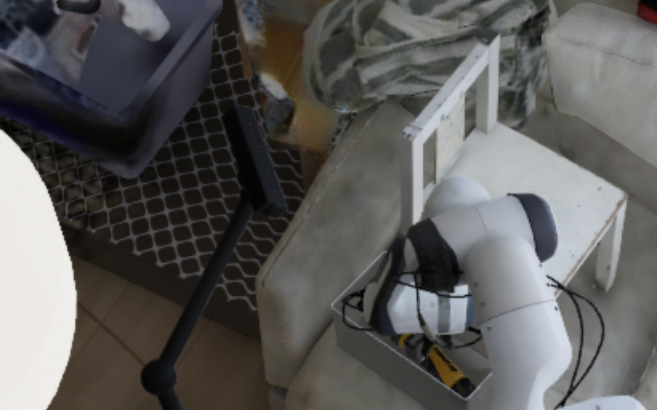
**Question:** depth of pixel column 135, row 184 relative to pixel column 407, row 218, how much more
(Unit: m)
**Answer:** 0.87 metres

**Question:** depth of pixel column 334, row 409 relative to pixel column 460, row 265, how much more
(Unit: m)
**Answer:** 0.79 metres

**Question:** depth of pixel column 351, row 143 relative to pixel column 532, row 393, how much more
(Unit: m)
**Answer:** 0.96 metres

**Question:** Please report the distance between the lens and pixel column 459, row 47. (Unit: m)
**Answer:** 3.71 metres

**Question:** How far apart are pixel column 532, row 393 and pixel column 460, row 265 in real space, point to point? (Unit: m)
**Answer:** 0.22 metres

